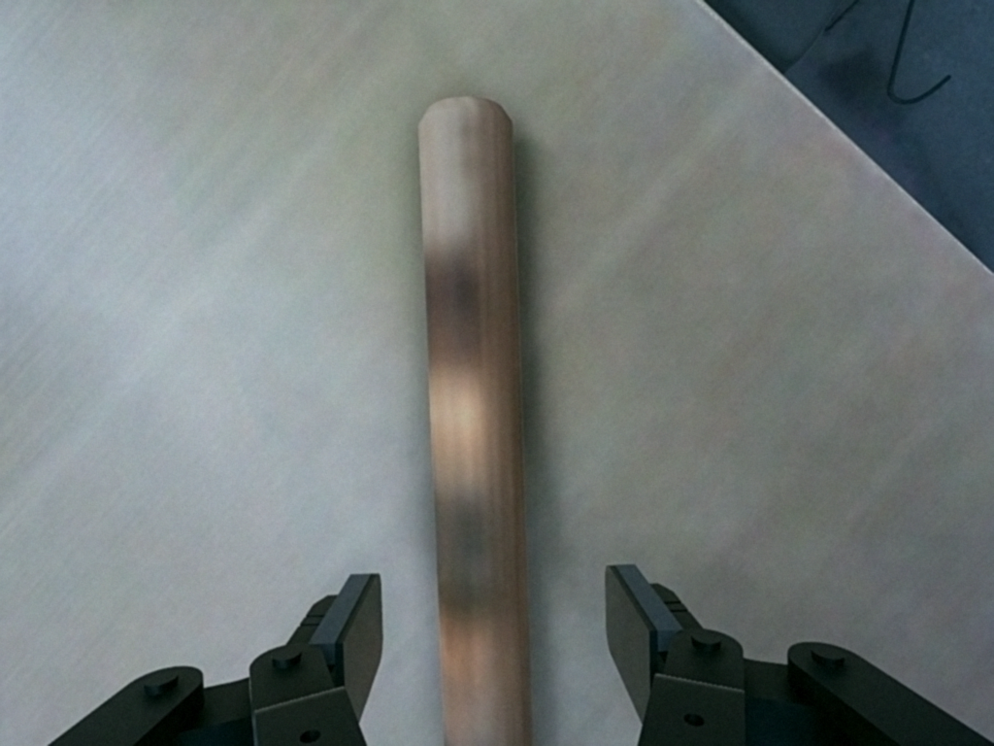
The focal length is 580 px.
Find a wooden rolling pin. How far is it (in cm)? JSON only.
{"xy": [455, 146], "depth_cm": 15.2}
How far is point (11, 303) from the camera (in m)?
0.178
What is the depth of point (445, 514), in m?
0.161
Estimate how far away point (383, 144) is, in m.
0.178
